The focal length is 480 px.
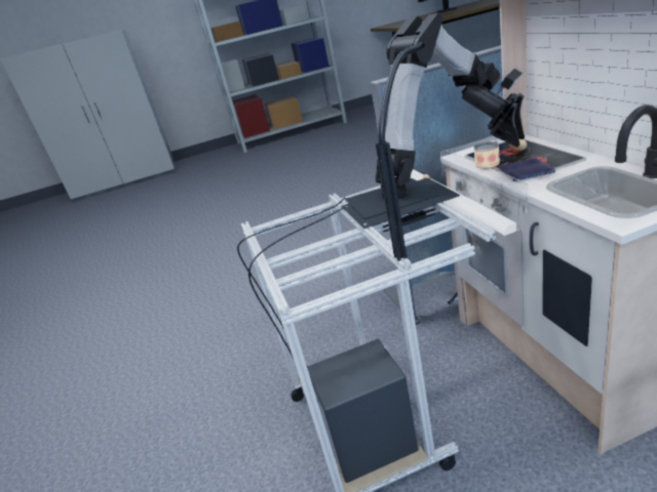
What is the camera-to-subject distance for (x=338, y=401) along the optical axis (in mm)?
1048

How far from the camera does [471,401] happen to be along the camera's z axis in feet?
4.584

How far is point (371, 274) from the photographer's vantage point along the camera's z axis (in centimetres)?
211.8

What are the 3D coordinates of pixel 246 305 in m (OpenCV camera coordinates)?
(-0.361, 0.265, 2.101)

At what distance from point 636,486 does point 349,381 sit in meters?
0.702

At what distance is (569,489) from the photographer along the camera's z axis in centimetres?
111.7

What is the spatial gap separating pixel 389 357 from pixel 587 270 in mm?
474

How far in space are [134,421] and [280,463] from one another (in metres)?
0.587

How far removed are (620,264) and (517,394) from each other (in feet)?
2.001

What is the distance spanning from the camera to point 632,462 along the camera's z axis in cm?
114.1

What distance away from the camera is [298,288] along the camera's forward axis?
213.9cm

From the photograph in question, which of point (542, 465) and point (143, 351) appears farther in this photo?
point (143, 351)

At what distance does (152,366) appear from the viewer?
1.861 m

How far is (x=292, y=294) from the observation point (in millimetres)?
2105

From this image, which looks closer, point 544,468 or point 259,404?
point 544,468

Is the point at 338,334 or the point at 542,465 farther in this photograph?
the point at 338,334

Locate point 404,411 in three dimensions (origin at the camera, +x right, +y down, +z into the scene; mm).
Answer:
(179, 389, 1115)
